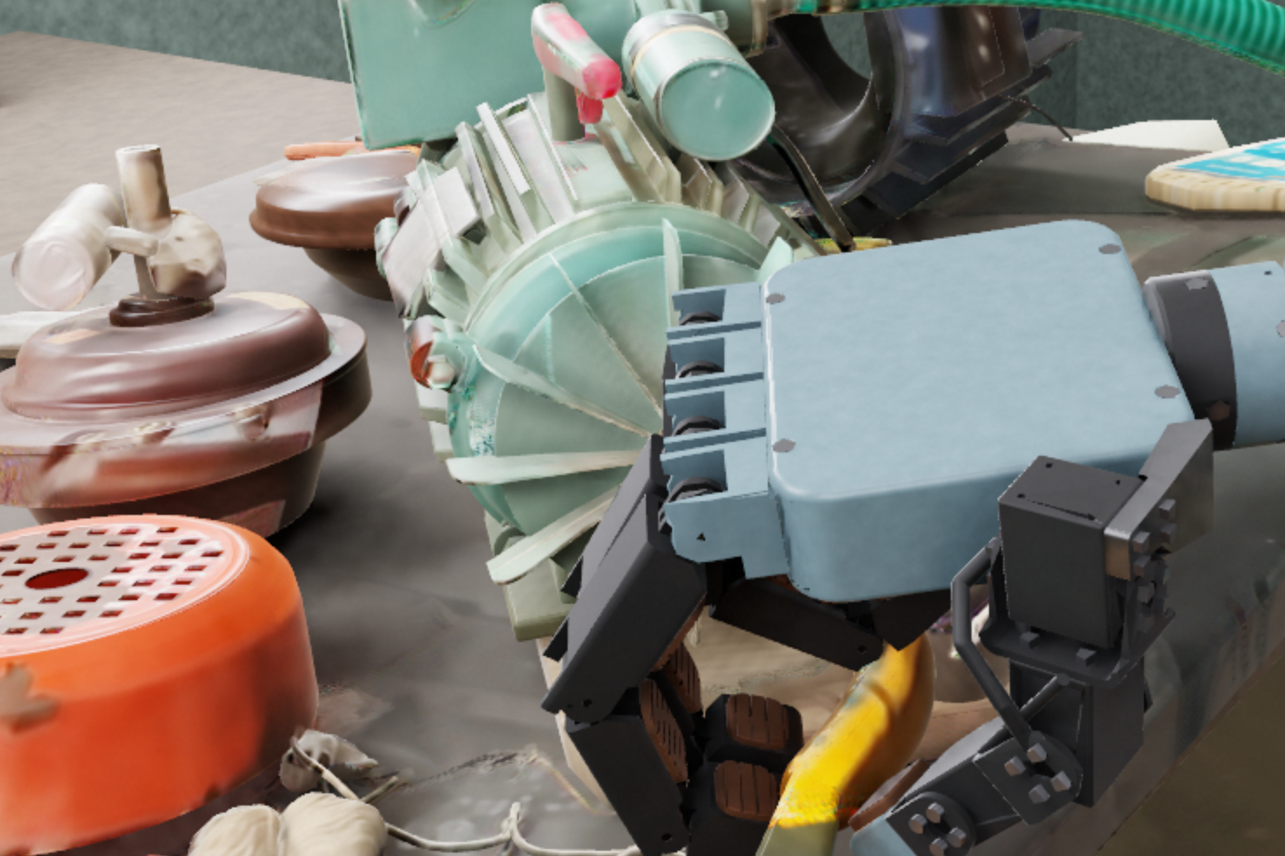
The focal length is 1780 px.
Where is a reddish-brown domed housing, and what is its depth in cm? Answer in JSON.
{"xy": [75, 437], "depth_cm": 62.4}
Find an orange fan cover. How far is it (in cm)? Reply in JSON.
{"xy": [114, 639], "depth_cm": 50.1}
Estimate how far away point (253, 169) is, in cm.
121.8
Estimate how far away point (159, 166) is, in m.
0.674
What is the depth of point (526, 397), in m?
0.503
